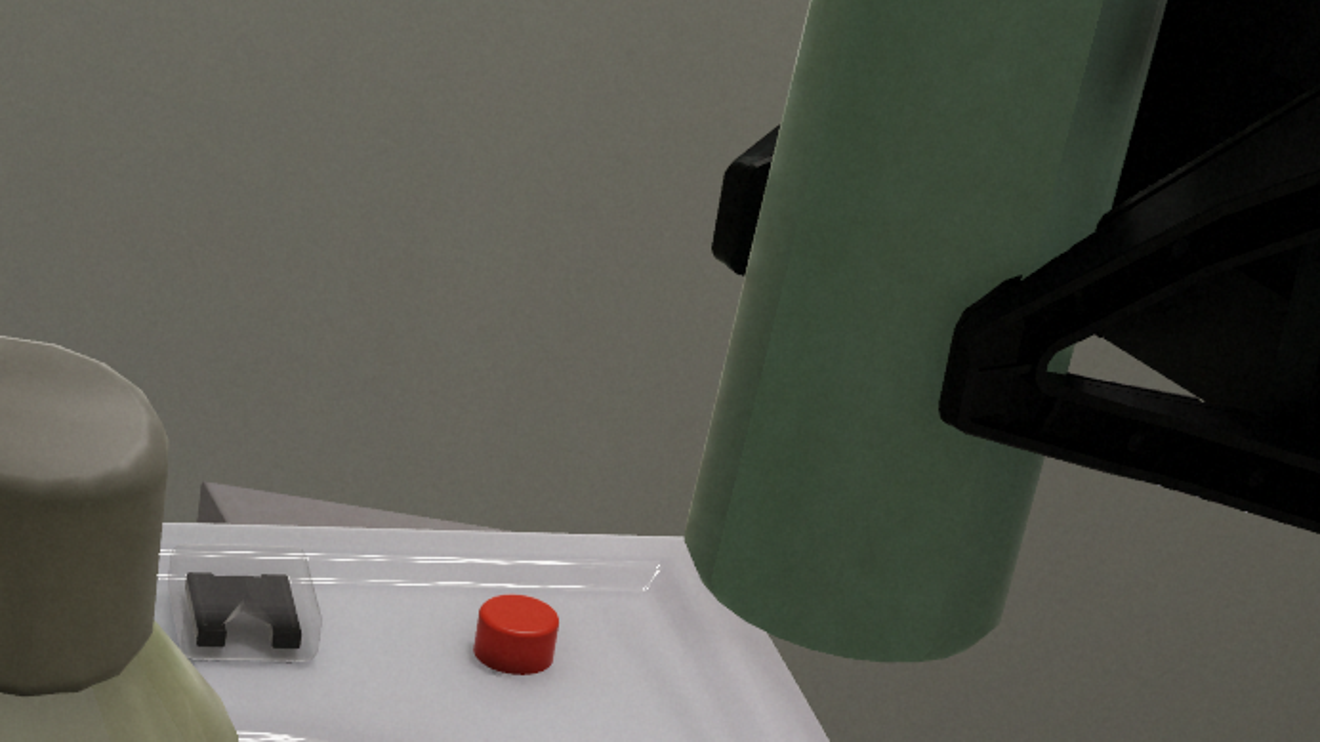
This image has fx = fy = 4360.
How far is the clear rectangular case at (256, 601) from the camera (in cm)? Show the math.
Physical size ≈ 5.2 cm
Edge pixels: (170, 600), (318, 603)
Size in pixels = √((318 − 170)² + (603 − 600)²) = 148 px
Distance from the camera = focal length × physical size ÷ size in pixels = 4360 × 5.2 ÷ 148 = 153.2 cm
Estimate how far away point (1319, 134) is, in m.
0.52
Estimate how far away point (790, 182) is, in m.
0.51
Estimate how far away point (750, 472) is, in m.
0.52
